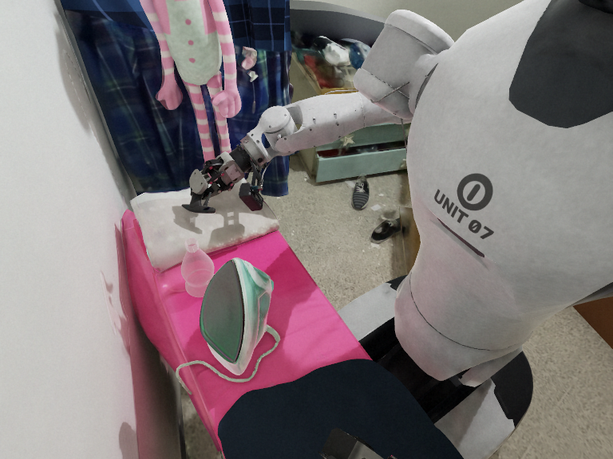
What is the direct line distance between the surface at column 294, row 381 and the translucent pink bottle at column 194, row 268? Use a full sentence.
Measured in 3D, the distance from the surface at column 294, row 381 to the translucent pink bottle at column 194, row 268 is 29.1 centimeters.

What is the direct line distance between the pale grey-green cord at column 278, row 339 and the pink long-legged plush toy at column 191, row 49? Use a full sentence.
Measured in 3D, the distance from the pale grey-green cord at column 278, row 339 to the pink long-legged plush toy at column 191, row 49 is 66.8 centimeters.

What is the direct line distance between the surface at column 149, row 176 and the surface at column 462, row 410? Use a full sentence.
Measured in 3D, the distance from the surface at column 149, row 176 to the surface at column 462, row 410 is 118.1 centimeters.

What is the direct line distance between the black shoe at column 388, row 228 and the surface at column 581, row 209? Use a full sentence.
Measured in 3D, the distance from the black shoe at column 388, row 228 to the surface at column 581, row 209 is 165.4 centimeters.

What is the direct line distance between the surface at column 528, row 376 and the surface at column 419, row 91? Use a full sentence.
Measured in 3D, the distance from the surface at column 528, row 376 to the surface at column 419, row 91 is 110.3 centimeters.

